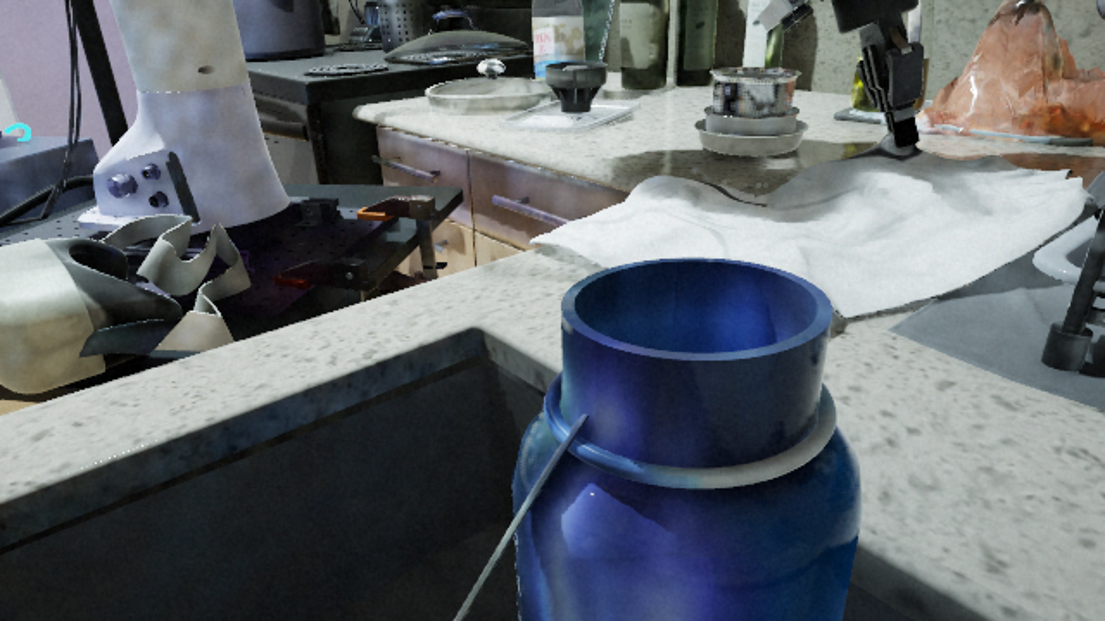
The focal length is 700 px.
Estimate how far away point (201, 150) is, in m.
0.722
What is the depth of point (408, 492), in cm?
44.2
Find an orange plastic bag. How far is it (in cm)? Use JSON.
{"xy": [1041, 97], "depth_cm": 83.0}
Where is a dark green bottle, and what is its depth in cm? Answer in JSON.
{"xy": [688, 56], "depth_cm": 129.7}
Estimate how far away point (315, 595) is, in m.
0.420
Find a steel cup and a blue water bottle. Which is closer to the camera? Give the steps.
Steel cup: pixel (746, 88), depth ≈ 79.1 cm
Blue water bottle: pixel (698, 423), depth ≈ 15.6 cm
Depths: 15.6 < 79.1
Answer: blue water bottle
